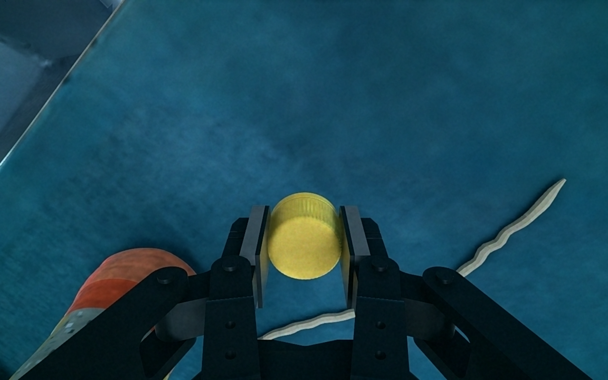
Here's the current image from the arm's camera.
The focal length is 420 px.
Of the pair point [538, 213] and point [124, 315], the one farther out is point [538, 213].
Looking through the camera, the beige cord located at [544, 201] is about twenty centimetres away.
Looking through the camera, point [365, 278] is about twelve centimetres away.
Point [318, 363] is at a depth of ten centimetres.
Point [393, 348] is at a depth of nine centimetres.
